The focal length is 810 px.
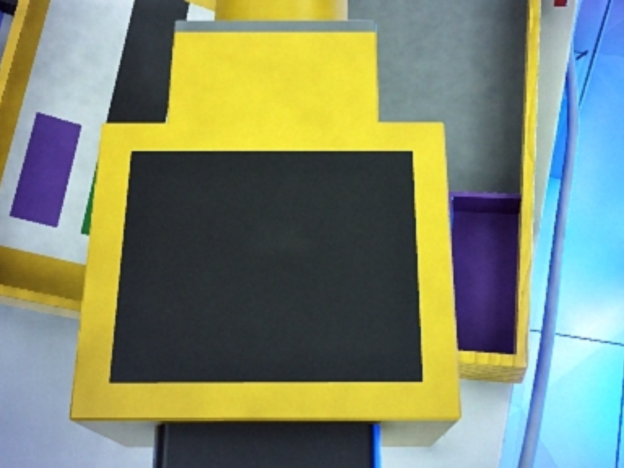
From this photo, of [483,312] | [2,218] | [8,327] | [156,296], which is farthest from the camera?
[8,327]

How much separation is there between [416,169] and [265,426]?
0.04 m

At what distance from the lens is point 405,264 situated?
0.09 metres

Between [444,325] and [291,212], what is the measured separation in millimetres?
22

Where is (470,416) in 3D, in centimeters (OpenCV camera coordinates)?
(4.4, 5.1, 22.3)

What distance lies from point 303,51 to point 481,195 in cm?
13.4

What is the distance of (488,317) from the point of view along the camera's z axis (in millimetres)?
227

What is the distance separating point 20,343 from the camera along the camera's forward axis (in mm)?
255

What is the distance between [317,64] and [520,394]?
903 mm

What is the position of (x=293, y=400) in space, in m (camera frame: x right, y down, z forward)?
(-0.002, 0.018, 0.087)

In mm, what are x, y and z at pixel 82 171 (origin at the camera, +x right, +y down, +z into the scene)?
(-62, -17, 219)

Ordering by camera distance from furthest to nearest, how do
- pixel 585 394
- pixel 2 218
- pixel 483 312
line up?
pixel 585 394 → pixel 483 312 → pixel 2 218

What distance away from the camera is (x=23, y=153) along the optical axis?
0.21m

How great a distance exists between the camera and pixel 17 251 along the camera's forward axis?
0.677ft

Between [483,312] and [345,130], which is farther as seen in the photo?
[483,312]

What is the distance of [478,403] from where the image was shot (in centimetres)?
22.3

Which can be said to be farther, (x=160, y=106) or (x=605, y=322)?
(x=605, y=322)

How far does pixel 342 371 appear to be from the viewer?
0.09 metres

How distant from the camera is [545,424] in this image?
929mm

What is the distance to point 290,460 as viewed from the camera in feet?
0.28

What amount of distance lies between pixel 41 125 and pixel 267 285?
147mm

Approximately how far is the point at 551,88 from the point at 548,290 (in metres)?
0.06

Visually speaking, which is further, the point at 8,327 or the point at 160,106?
the point at 8,327
